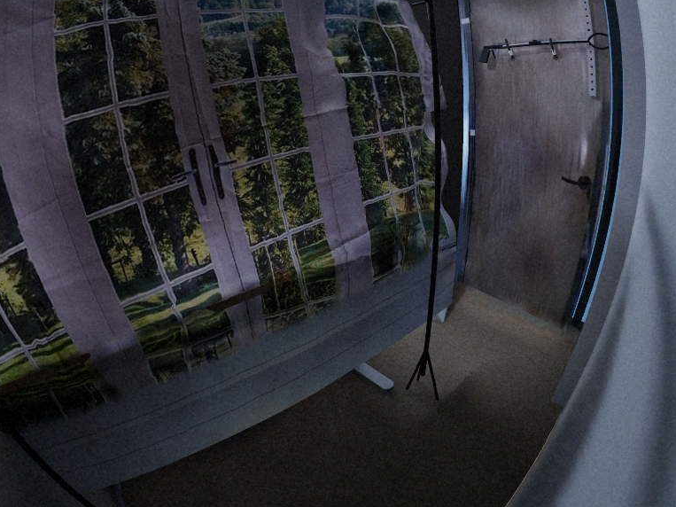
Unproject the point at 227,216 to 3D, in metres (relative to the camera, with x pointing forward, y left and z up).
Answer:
(0.708, 0.259, 0.086)

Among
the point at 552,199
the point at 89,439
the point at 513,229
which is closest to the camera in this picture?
the point at 89,439

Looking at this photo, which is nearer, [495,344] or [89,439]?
[89,439]

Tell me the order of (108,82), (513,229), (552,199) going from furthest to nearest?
(513,229) > (552,199) > (108,82)

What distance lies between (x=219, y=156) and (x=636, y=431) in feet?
2.603

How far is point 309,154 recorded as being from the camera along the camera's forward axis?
814 millimetres

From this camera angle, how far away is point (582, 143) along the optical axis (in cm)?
132.2

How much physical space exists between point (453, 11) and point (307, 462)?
277.4cm

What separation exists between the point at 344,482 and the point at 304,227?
1005mm

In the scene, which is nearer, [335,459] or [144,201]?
[144,201]

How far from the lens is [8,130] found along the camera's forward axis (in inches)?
12.53

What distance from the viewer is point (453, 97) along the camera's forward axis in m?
1.958

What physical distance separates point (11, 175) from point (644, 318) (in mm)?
1032

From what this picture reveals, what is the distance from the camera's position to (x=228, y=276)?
730 millimetres

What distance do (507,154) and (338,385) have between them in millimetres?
1730

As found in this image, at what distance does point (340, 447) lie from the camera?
47.23 inches

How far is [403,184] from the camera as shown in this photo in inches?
41.06

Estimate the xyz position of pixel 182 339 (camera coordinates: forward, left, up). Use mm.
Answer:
(681, 375, -206)

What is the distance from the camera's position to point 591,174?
133.2 centimetres

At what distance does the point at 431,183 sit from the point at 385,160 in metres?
0.261

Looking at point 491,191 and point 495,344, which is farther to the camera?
point 491,191

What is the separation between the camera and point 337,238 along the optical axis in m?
0.926

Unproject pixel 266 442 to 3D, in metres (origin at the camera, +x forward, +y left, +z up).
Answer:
(1.227, 0.323, -0.852)
